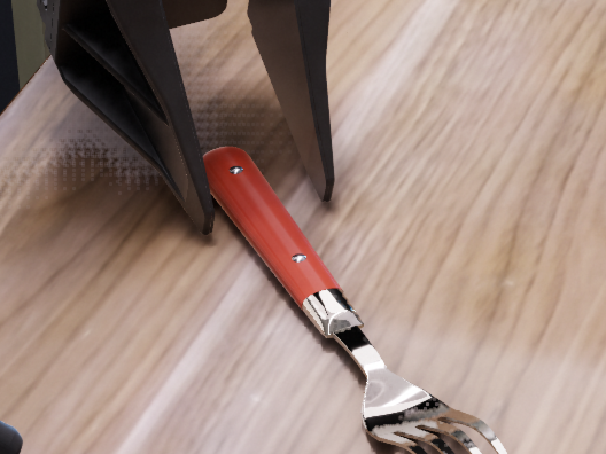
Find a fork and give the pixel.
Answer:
(303, 273)

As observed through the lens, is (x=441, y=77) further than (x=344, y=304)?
Yes

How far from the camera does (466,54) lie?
109.0cm

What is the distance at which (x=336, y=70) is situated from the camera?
1084 millimetres

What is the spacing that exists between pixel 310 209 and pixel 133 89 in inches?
2.65

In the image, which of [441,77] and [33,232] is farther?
[441,77]

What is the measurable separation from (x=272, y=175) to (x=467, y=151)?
0.064 metres

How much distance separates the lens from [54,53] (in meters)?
1.031

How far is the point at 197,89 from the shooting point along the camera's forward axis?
107.7cm

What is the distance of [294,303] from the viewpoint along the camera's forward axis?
0.978 meters

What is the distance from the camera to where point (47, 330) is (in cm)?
97.0

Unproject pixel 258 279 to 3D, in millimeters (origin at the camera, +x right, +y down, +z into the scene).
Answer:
(-13, 16, 988)

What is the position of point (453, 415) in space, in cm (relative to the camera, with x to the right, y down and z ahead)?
(4.3, 5.4, 91.8)

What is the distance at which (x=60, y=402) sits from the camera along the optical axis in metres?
0.941

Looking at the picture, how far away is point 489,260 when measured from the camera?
99.2 centimetres

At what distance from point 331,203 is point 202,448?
127 millimetres

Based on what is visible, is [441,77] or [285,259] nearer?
[285,259]
